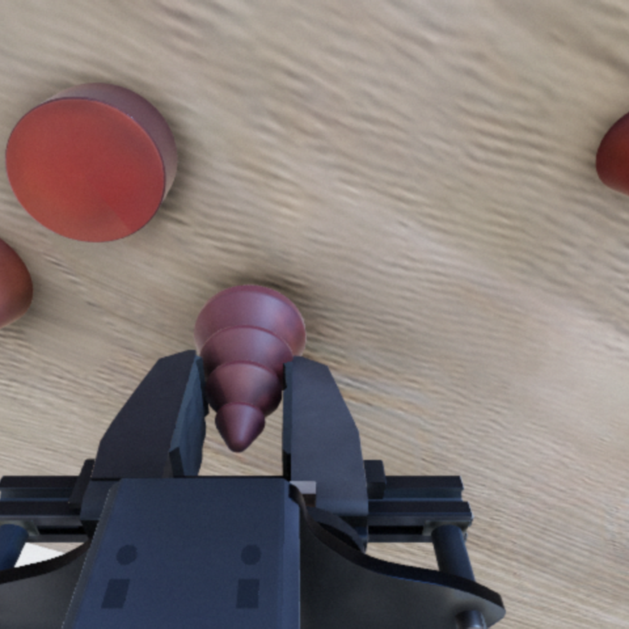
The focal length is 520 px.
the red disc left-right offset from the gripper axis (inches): left 1.6
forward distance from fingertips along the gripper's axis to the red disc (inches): 0.7
